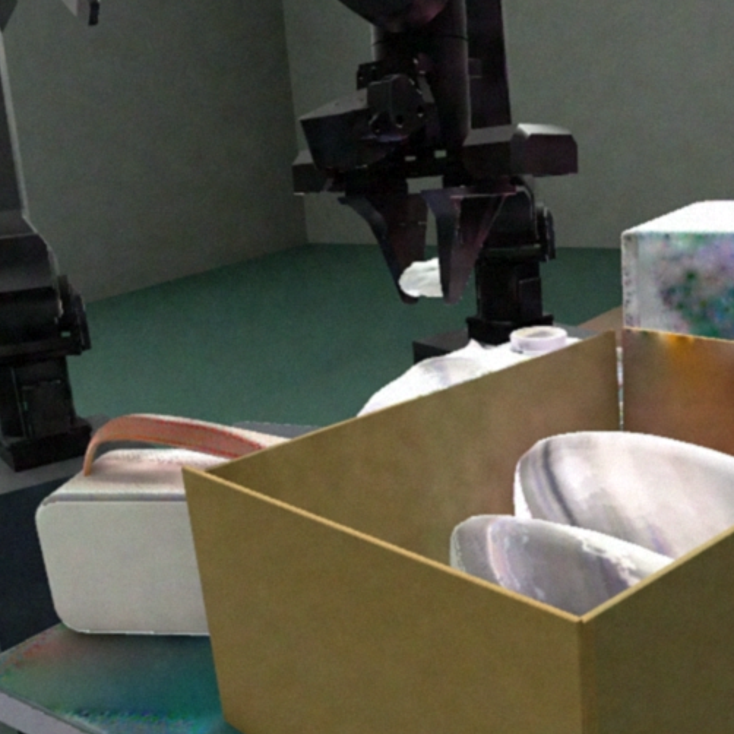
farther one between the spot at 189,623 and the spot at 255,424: The spot at 255,424.
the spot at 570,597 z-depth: 44.3 cm.
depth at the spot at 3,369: 79.5 cm.
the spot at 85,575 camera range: 52.5 cm.
